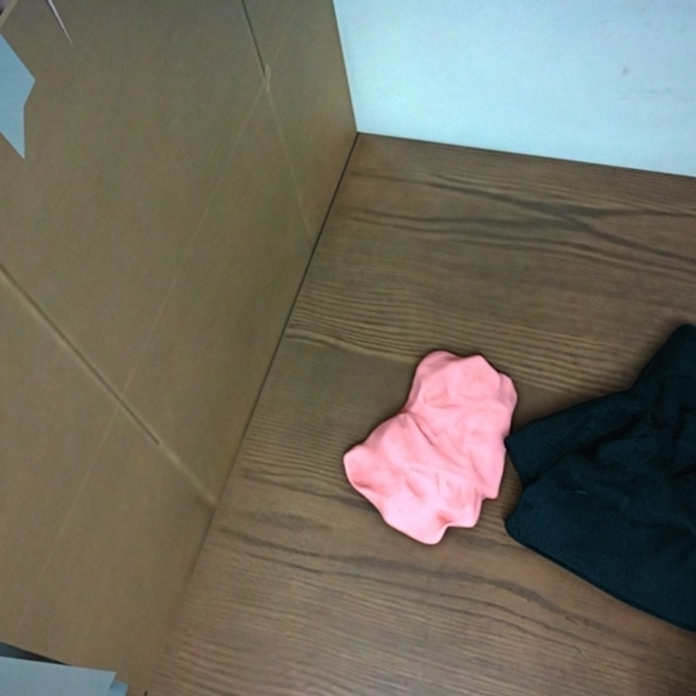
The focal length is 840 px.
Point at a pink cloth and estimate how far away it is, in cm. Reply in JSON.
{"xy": [444, 433], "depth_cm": 94.3}
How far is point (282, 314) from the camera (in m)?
1.063
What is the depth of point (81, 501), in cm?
68.5
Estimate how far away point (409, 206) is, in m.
1.147
